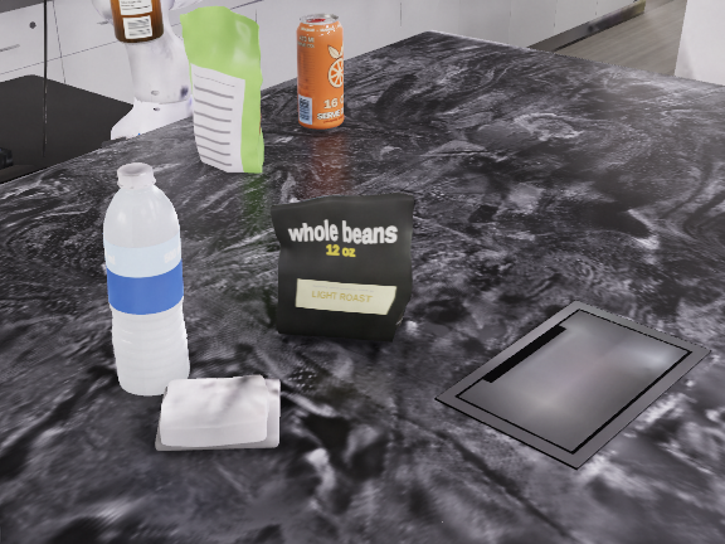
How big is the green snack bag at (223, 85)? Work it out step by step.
True size ≈ 21.3 cm
Edges: (218, 6), (230, 172)
Size in pixels = √((230 − 218)² + (172 − 6)²) = 166 px
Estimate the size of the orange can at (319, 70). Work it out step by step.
True size ≈ 16.2 cm
Edges: (319, 14), (319, 130)
Size in pixels = 130 − 14 = 116 px
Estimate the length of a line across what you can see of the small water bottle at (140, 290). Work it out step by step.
True size ≈ 6.4 cm
Edges: (108, 293), (183, 288)
Size in pixels = √((183 − 108)² + (293 − 288)²) = 75 px
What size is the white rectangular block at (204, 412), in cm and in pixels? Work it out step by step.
True size ≈ 9.9 cm
Edges: (159, 414), (279, 411)
Size in pixels = √((279 − 159)² + (414 − 411)²) = 120 px
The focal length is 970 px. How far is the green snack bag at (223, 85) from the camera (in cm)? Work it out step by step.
Distance = focal length × true size ÷ size in pixels = 970 × 21.3 ÷ 166 = 124.5 cm
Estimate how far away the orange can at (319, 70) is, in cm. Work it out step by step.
Distance = focal length × true size ÷ size in pixels = 970 × 16.2 ÷ 116 = 135.5 cm
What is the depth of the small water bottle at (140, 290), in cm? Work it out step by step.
Distance = focal length × true size ÷ size in pixels = 970 × 6.4 ÷ 75 = 82.8 cm
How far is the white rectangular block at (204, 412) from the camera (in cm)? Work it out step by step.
Distance = focal length × true size ÷ size in pixels = 970 × 9.9 ÷ 120 = 80.0 cm
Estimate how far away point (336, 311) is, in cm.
90.6
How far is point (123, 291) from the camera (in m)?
0.809
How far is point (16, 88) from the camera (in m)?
2.463
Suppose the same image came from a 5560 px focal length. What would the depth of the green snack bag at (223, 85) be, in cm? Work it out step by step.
Distance = focal length × true size ÷ size in pixels = 5560 × 21.3 ÷ 166 = 713.4 cm
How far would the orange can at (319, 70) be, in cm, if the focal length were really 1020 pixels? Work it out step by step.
Distance = focal length × true size ÷ size in pixels = 1020 × 16.2 ÷ 116 = 142.4 cm
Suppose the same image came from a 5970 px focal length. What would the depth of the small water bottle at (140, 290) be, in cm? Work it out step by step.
Distance = focal length × true size ÷ size in pixels = 5970 × 6.4 ÷ 75 = 509.4 cm
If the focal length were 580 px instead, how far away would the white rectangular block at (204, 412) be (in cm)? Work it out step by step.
Distance = focal length × true size ÷ size in pixels = 580 × 9.9 ÷ 120 = 47.9 cm
